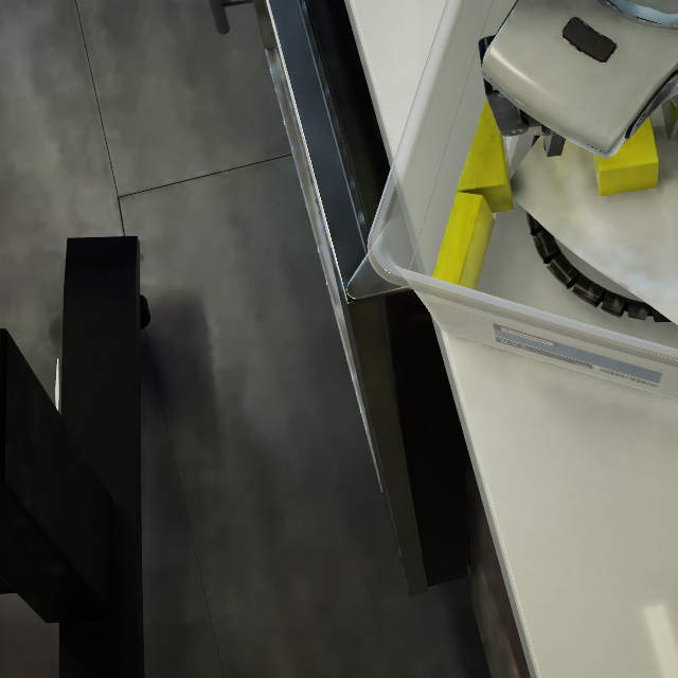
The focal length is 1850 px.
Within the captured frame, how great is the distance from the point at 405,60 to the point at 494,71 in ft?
0.868

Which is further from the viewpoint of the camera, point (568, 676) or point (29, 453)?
point (29, 453)

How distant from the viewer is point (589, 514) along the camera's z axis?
0.882 m

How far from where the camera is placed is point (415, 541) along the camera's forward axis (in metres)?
1.483

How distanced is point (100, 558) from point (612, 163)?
801 mm

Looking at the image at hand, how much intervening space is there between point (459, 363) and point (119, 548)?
0.799 m

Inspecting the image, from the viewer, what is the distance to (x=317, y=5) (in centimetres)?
104.5

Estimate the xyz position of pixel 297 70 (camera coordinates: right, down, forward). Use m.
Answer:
(-0.023, -0.150, 1.035)

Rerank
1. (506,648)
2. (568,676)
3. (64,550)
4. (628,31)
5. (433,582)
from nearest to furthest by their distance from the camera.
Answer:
(628,31) → (568,676) → (506,648) → (64,550) → (433,582)

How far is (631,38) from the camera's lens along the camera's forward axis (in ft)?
2.301

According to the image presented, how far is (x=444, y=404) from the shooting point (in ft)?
3.891

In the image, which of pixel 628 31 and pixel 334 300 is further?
pixel 334 300

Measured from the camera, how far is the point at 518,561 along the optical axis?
2.877ft

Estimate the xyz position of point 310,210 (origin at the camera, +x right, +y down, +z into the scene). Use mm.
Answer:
(-26, -118, 1697)

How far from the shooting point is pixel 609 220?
0.926 metres

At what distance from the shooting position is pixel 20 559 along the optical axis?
1422 millimetres

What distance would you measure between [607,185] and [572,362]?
97 millimetres

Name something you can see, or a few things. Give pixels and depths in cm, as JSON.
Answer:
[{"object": "yellow rectangular block", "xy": [465, 245], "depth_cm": 89.5}, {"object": "black segmented tube", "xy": [559, 272], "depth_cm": 90.7}]
